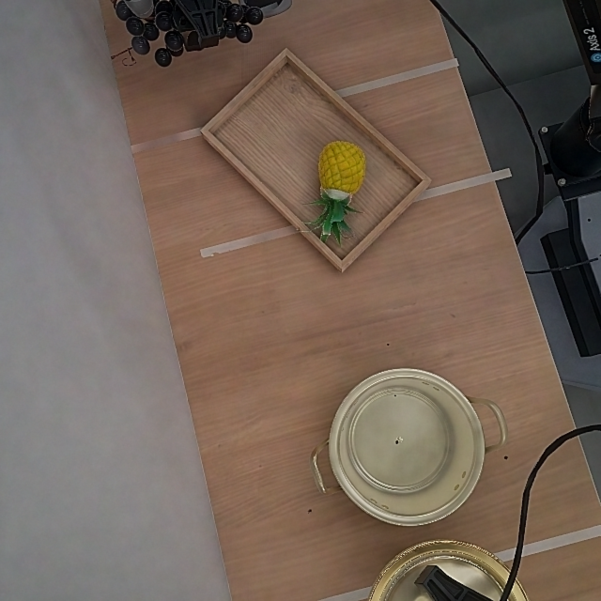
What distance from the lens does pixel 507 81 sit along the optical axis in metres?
1.48

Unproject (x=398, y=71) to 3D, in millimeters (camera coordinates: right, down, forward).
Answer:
(130, -304, 745)

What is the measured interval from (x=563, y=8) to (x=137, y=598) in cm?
135.6

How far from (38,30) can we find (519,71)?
1.28 m

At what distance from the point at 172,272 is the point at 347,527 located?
14.97 inches

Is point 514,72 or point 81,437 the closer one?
point 81,437

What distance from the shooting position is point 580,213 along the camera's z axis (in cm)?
115.1

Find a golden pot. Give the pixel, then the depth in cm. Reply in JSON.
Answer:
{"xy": [407, 436], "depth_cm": 67.5}

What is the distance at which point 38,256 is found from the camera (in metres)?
0.39

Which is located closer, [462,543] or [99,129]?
[462,543]

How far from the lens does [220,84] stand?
756 millimetres

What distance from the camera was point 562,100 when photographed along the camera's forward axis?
4.917 feet

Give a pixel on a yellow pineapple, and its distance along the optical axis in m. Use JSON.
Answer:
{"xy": [345, 181], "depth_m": 0.665}

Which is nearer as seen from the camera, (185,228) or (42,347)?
(42,347)

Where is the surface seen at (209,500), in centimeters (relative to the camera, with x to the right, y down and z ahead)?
(-10.9, 24.2, 67.7)

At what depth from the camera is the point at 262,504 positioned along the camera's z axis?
67.4 cm

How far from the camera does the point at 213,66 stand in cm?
76.0

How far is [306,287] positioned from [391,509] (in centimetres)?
27.8

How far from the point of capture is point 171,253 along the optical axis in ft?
2.38
